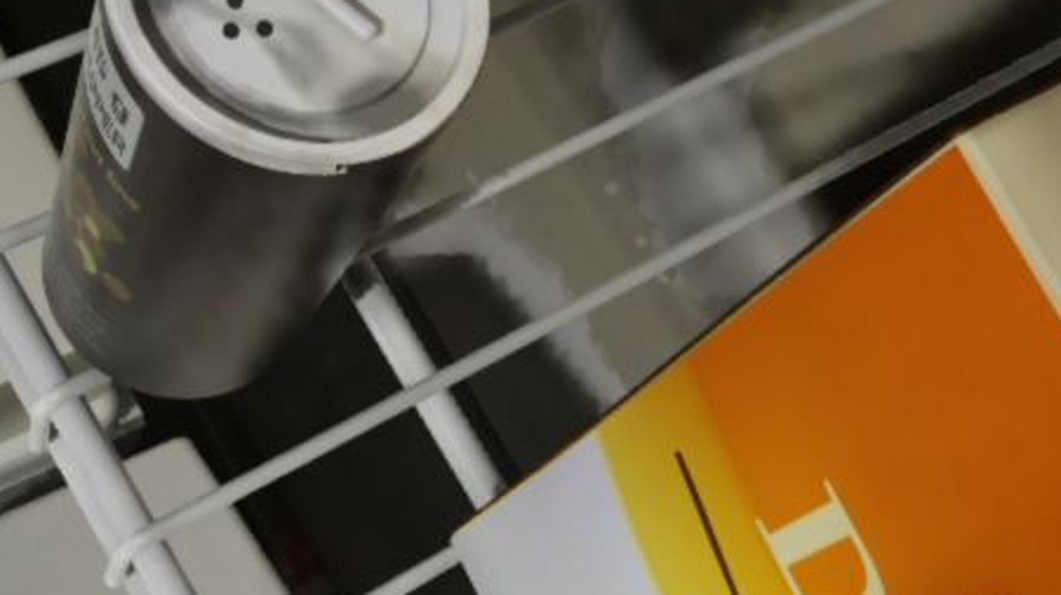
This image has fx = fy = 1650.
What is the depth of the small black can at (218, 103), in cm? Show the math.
Real size ~ 4.1 cm
Edges: (80, 75), (432, 146)
Size in the image = sqrt((432 - 80)**2 + (146 - 75)**2) = 359 px
Distance from the camera = focal length * real size / size in the image = 1650 * 4.1 / 359 = 18.8 cm
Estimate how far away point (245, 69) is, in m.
0.17
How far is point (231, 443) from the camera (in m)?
1.33
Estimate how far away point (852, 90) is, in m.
0.55
